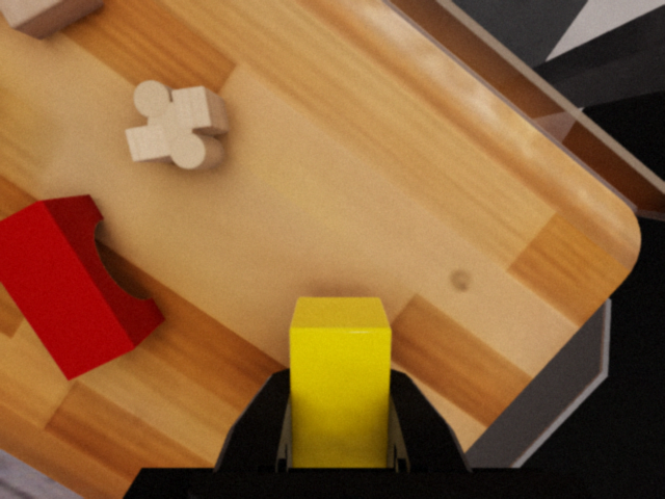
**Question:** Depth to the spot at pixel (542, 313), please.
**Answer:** 0.176 metres

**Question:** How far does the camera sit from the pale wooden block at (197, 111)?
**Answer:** 0.134 metres

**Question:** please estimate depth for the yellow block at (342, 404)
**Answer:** 0.123 metres

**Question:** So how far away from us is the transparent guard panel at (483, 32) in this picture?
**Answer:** 0.129 metres

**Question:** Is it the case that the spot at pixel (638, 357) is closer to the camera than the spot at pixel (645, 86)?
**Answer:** no

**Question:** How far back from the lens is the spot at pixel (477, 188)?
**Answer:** 0.165 metres

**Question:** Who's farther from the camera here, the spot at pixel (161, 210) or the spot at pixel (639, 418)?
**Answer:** the spot at pixel (639, 418)

